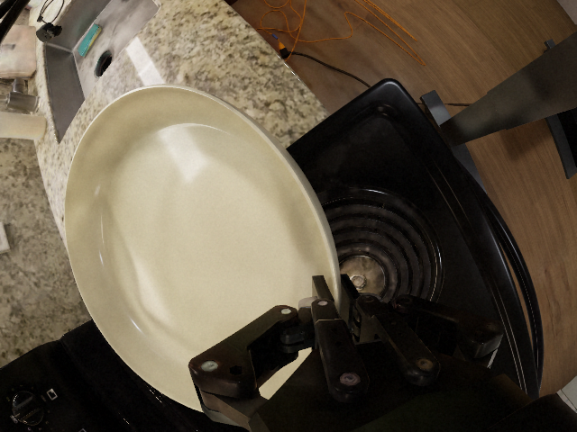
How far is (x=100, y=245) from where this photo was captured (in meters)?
0.247

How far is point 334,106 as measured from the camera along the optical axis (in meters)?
1.078

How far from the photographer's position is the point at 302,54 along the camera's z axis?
1060mm

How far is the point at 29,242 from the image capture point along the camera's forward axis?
357 millimetres

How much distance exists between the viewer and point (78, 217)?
0.718ft

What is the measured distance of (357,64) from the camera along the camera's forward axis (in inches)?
40.39

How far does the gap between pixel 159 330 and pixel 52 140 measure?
56.6cm

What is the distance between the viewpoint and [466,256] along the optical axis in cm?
21.6

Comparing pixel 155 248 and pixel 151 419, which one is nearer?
pixel 155 248

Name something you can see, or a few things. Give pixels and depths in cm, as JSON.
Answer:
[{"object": "sponge", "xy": [94, 28], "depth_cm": 50.4}]

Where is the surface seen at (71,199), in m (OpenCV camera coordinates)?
(-0.228, -0.018, 0.203)

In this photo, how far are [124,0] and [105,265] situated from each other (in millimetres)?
843

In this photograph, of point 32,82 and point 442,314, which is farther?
point 32,82

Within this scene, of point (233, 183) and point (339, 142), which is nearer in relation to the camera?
point (233, 183)

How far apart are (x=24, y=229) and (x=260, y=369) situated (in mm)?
635

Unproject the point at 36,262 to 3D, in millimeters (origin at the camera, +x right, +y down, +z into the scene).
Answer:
(-540, 100, 356)

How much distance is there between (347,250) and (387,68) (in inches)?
44.24

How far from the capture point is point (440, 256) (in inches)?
8.64
